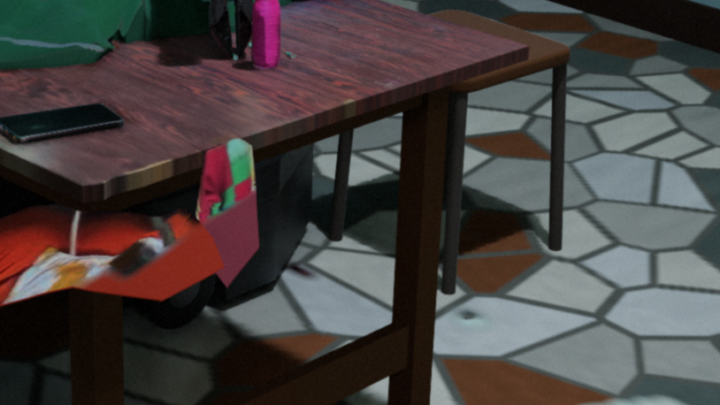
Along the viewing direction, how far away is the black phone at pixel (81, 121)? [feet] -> ~7.5 ft
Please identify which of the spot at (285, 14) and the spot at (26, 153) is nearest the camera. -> the spot at (26, 153)
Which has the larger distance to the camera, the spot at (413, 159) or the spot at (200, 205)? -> the spot at (413, 159)
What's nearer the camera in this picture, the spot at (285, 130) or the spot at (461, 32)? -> the spot at (285, 130)
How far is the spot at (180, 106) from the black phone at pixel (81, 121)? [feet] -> ~0.5 ft
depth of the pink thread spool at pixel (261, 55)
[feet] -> ~8.3 ft
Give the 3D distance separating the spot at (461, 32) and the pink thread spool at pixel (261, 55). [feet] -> ~1.2 ft
